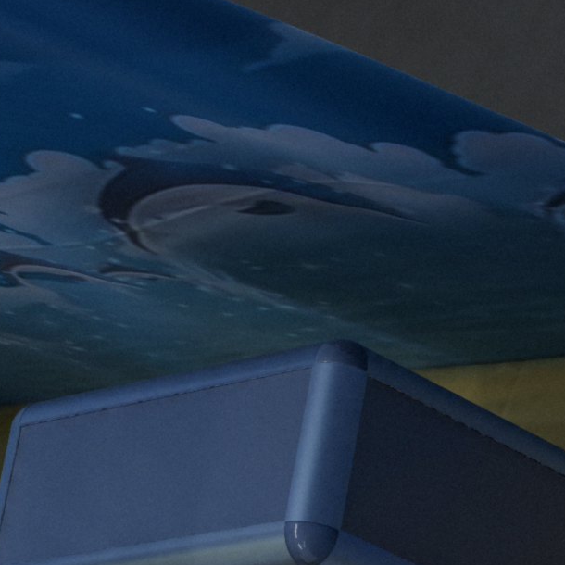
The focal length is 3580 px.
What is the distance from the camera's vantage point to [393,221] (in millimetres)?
1576

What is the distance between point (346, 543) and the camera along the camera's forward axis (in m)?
1.41

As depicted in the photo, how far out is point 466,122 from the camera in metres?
1.42

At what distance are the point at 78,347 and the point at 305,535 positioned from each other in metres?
0.51

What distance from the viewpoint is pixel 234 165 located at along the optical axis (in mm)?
1545

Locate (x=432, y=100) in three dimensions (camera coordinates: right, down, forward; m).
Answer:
(0.058, -0.071, 1.397)

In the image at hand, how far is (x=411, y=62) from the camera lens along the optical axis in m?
3.15

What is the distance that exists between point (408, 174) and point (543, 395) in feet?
0.99

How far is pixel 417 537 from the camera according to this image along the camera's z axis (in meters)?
1.44

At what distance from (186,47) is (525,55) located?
168.4cm

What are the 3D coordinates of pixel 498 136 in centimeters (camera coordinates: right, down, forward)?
(8.6, -5.8, 142.6)

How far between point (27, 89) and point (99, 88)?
37mm

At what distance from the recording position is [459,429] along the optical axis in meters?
1.46

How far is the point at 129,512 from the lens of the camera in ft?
4.87

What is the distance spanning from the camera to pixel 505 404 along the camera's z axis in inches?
69.88

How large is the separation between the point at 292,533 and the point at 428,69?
175.7cm

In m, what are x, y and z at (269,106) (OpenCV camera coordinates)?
(-0.005, -0.070, 1.434)
